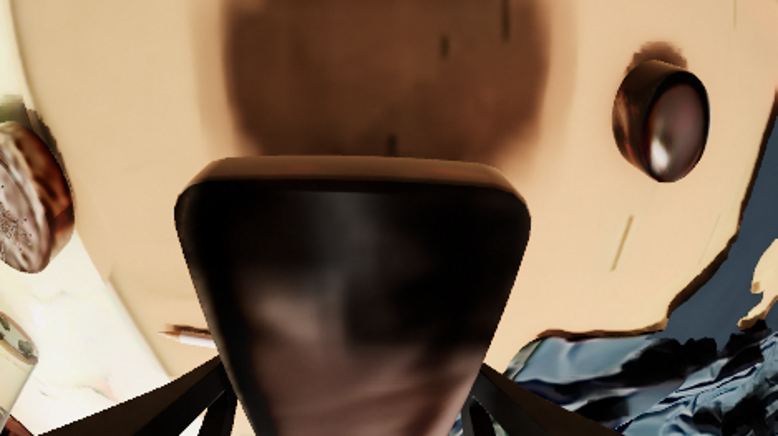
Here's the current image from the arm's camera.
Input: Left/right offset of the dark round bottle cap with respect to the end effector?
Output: That's 130 millimeters right.
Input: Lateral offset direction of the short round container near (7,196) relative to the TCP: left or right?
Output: Should be left.
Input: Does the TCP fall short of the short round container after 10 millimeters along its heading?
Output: yes
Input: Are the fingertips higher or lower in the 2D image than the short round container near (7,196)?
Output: In the 2D image, the fingertips appear lower than the short round container near (7,196).
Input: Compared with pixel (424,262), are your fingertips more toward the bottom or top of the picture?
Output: The fingertips are closer to the bottom edge than pixel (424,262).
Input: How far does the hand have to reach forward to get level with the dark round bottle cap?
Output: Something like 21 millimeters.
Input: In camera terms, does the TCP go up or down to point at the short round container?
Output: Up, in the camera frame.
